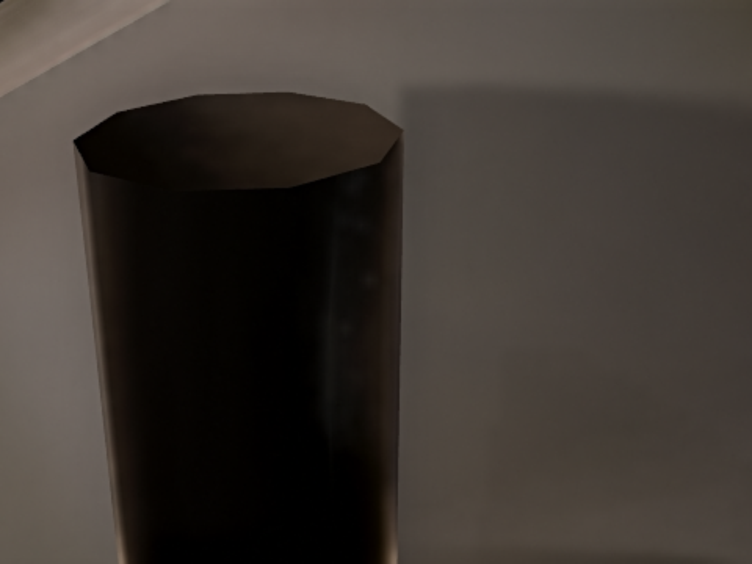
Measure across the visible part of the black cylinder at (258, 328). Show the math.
Real size ≈ 2.9 cm
Endpoints: (92, 328), (401, 328)
Size in pixels = 401 − 92 = 309 px
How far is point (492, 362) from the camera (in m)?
0.145
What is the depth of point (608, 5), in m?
0.127
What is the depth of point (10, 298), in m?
0.143
